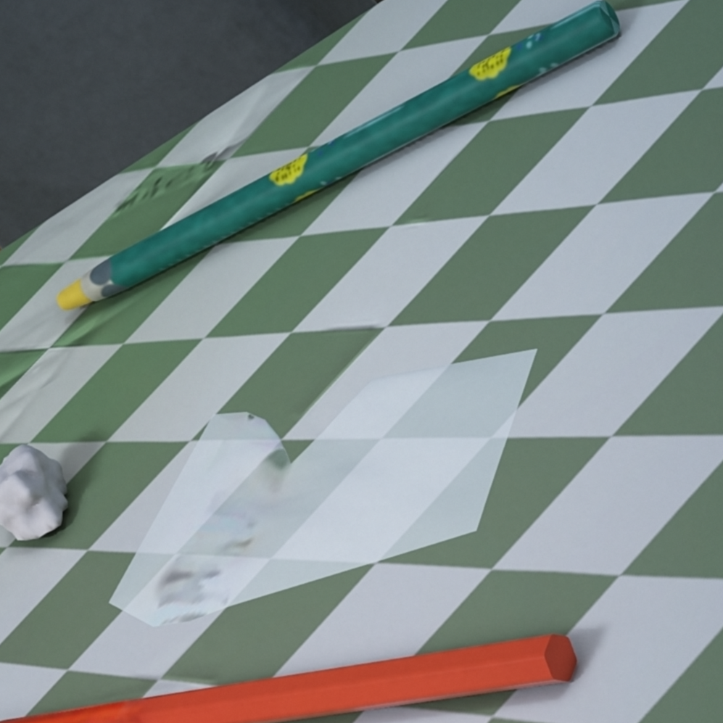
| foreground pick, the red-orange stick @ column 247, row 697 vs the crumpled tissue @ column 30, row 513 | the red-orange stick |
| estimated depth of the clear plastic bag @ column 396, row 494 | 53.2 centimeters |
| the point at column 31, row 469 camera range | 62.1 centimeters |
| the point at column 423, row 39 depth (from camera) | 67.7 centimeters |
| farthest of the point at column 5, row 145 and the point at column 496, row 281 | the point at column 5, row 145 |
